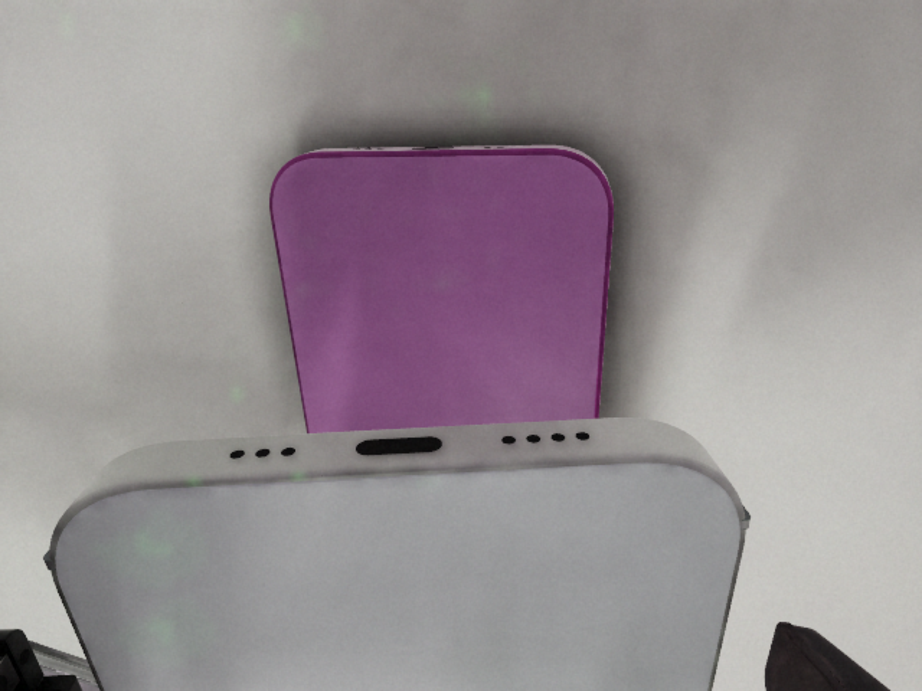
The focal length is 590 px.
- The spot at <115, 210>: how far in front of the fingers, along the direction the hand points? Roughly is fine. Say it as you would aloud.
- nine centimetres
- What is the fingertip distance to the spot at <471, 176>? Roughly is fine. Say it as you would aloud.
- nine centimetres
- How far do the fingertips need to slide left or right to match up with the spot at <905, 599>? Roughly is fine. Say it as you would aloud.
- thirteen centimetres to the right
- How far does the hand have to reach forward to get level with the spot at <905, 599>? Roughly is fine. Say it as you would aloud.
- six centimetres
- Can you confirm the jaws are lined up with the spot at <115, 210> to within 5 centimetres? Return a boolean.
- false
